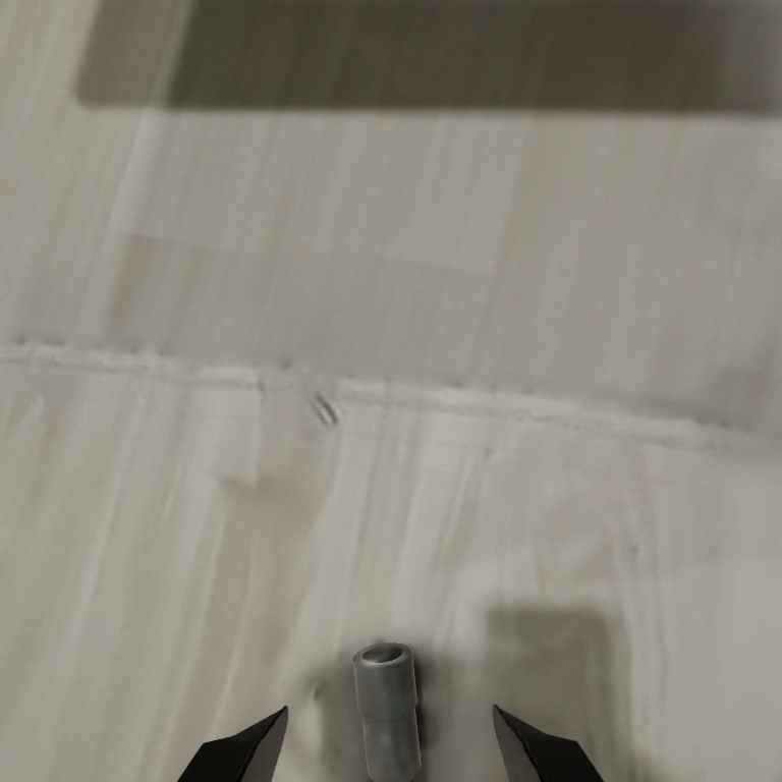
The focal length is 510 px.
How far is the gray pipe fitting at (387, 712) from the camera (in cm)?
18.9
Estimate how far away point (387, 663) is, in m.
0.191
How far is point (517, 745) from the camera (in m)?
0.115
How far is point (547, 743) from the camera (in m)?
0.109
